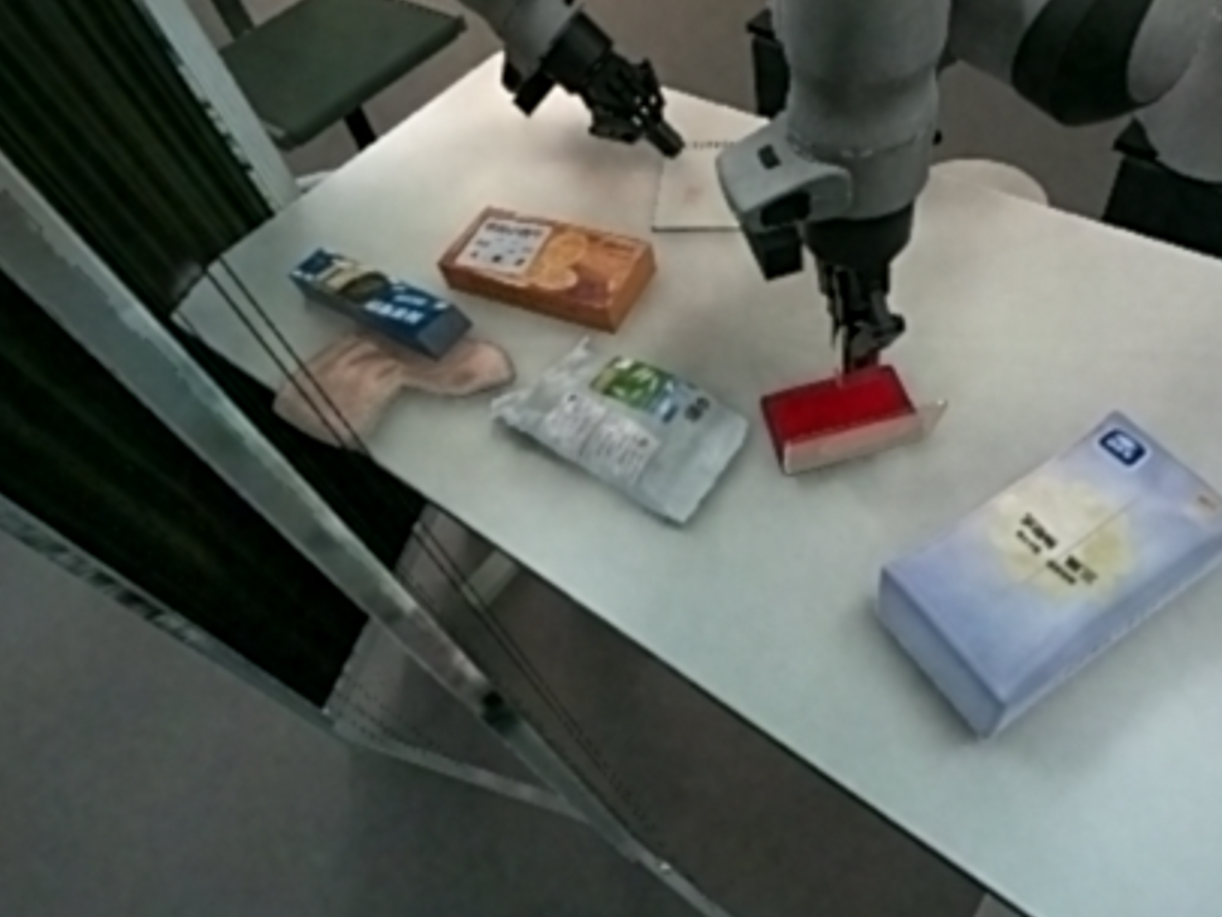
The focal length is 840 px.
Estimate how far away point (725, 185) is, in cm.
51.7
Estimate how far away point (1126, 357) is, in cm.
73.2
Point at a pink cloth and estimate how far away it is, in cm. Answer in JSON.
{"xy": [360, 390], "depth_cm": 79.9}
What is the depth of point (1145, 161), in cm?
87.7
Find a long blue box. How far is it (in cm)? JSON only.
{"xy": [324, 272], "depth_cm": 88.7}
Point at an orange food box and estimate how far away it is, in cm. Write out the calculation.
Position in the image: (493, 251)
Edges: (535, 313), (558, 223)
Apparent span = √((558 − 535)² + (313 − 223)²) = 93 px
Physical span ≈ 10.1 cm
Distance from the camera = focal length × physical span / apparent span = 840 × 10.1 / 93 = 91.2 cm
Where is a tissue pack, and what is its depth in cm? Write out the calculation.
Position in the image: (1060, 541)
Edges: (920, 664), (1182, 464)
Apparent span = √((1182 − 920)² + (664 − 464)²) = 330 px
Physical span ≈ 22.5 cm
Distance from the camera = focal length × physical span / apparent span = 840 × 22.5 / 330 = 57.3 cm
